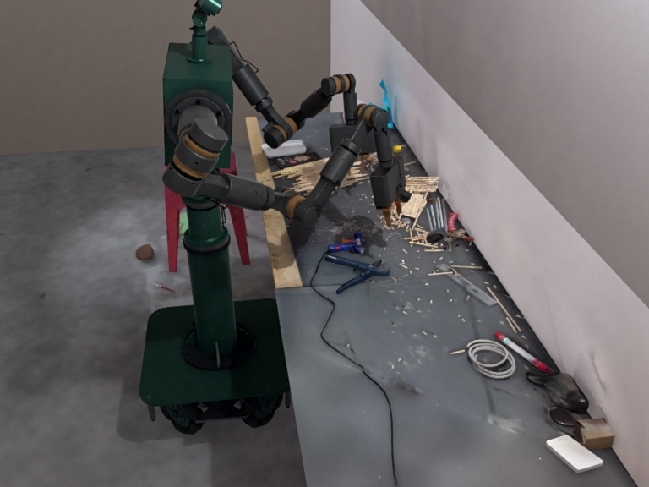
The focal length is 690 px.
Distance (the surface at (381, 86), the blue hot glue gun located at (356, 245)) (metres) = 1.15
closer to viewer the red plastic stool located at (173, 226) vs the blue cutting pliers located at (365, 267) = blue cutting pliers
the translucent flat strip located at (466, 282) distance from viewpoint (metres) = 1.89
farther from lens, the white rectangular slab located at (566, 449) or the blue hot glue gun located at (356, 245) = blue hot glue gun
more distant of the surface at (341, 357) / the small carton located at (590, 436) = surface at (341, 357)
